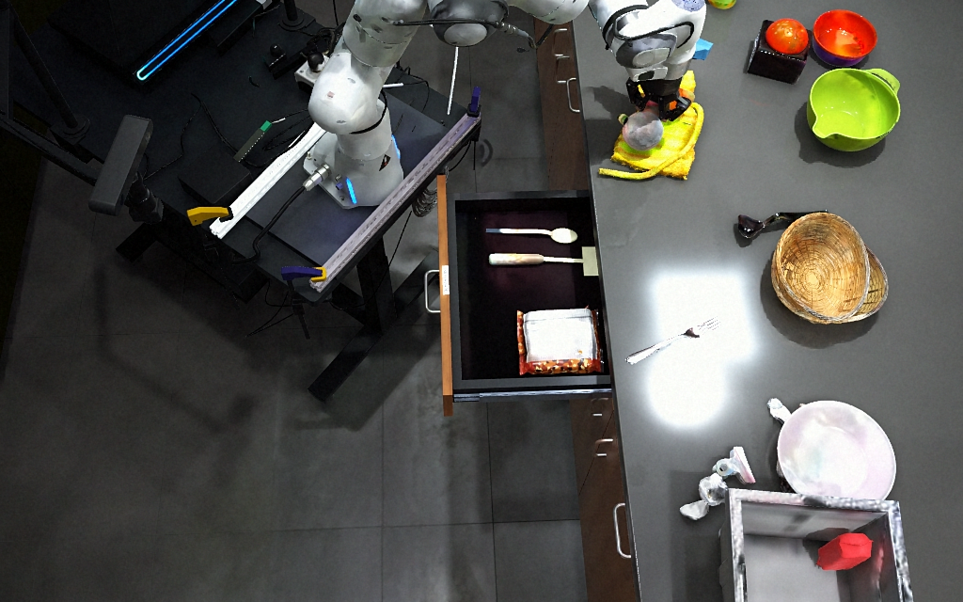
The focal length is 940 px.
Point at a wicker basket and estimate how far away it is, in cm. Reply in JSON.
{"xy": [834, 278], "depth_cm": 187.1}
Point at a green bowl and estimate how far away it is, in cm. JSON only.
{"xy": [848, 113], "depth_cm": 207.4}
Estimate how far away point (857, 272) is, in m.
1.849
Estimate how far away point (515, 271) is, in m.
2.017
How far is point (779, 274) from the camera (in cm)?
179.2
